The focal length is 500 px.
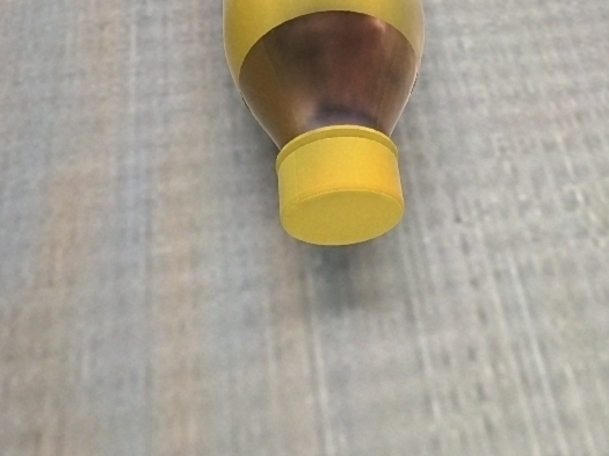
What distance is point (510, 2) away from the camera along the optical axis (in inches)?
8.24

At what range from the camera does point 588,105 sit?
187 millimetres

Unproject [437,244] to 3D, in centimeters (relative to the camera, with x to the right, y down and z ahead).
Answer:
(4.4, 0.6, 16.3)

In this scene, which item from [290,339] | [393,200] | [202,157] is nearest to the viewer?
[393,200]

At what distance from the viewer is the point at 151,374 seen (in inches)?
5.73

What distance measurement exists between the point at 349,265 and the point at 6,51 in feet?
0.502

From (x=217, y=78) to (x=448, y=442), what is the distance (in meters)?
0.148

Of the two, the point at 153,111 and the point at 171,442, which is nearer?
the point at 171,442

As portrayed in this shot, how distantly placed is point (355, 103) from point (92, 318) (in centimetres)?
10.0

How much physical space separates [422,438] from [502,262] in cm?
6.2

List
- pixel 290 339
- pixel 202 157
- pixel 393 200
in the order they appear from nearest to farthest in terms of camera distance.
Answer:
1. pixel 393 200
2. pixel 290 339
3. pixel 202 157

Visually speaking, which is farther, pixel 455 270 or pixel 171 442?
pixel 455 270

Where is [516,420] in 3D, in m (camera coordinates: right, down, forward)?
(0.061, 0.056, 0.139)

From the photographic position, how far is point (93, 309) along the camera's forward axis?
6.07 inches

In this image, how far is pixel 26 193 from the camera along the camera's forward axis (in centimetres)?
17.1

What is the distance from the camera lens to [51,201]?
6.70 inches

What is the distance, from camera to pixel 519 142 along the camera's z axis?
0.180m

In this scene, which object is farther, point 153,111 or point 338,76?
point 153,111

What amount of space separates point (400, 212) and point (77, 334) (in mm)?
102

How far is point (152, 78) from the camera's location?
0.630 ft

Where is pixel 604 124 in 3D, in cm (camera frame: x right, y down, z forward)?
(11.1, -3.8, 18.3)

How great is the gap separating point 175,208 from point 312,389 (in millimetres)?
74

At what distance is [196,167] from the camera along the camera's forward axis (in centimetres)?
17.6
